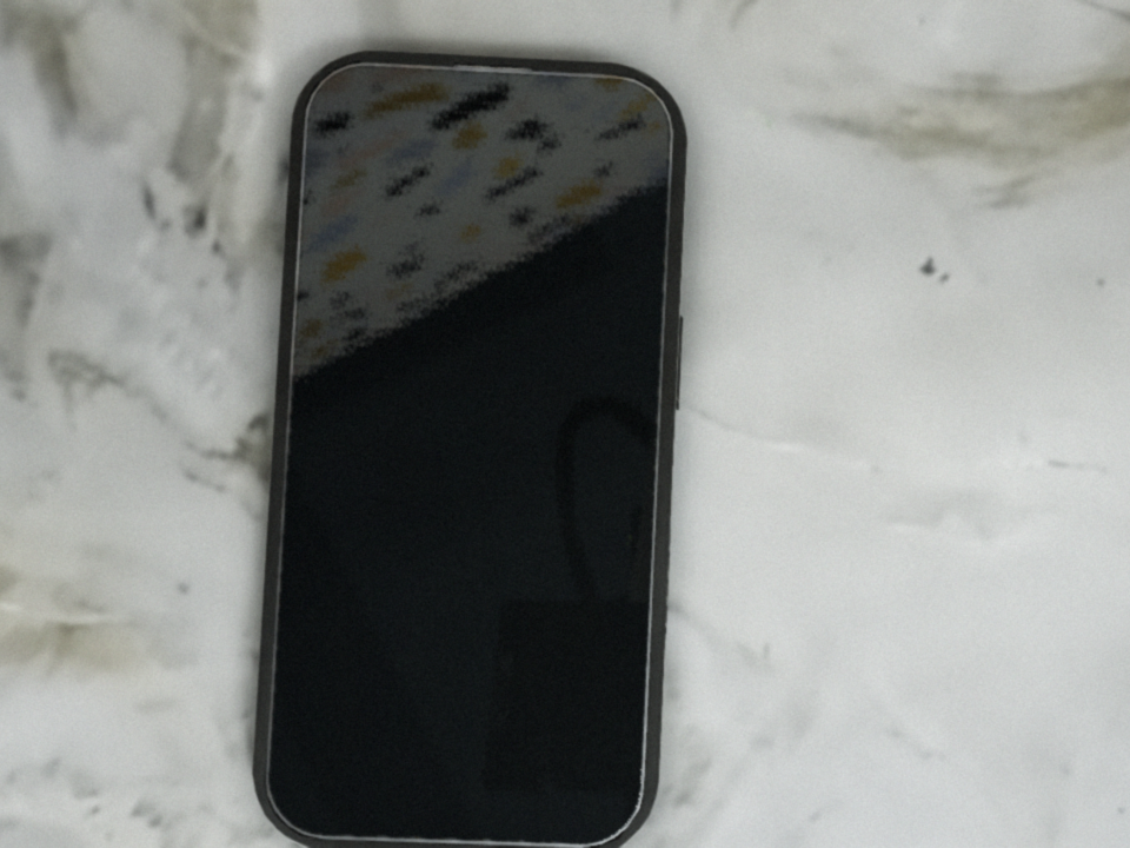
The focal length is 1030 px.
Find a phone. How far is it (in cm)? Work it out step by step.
Position in the image: (523, 613)
Edges: (452, 843), (487, 67)
Size in pixels = √((487 − 452)² + (843 − 67)²) = 777 px
True size ≈ 14.6 cm
Distance = focal length × true size ÷ size in pixels = 1030 × 14.6 ÷ 777 = 19.4 cm
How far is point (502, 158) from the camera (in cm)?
19.7
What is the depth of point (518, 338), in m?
0.196
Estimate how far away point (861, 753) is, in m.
0.204
